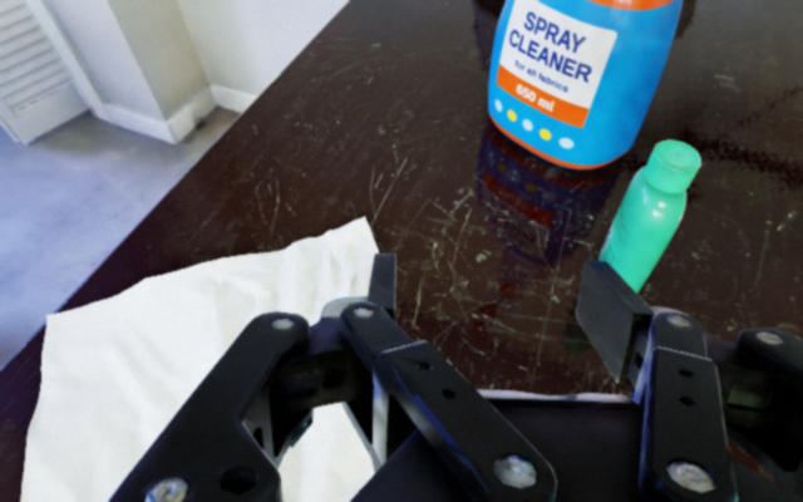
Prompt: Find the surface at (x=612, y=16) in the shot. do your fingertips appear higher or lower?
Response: lower

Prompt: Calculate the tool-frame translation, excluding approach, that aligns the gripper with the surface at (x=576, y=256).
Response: right 8.3 cm and down 5.3 cm

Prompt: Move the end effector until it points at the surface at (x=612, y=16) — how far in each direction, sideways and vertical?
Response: right 8.7 cm and up 8.7 cm

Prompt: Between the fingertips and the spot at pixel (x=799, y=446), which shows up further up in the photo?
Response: the fingertips

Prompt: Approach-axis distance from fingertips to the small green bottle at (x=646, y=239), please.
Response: 8.4 cm

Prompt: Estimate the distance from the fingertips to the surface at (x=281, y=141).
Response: 27.2 cm

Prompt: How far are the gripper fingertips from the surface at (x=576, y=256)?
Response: 17.2 cm

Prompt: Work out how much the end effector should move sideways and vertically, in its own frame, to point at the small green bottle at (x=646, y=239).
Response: right 9.6 cm and down 1.8 cm

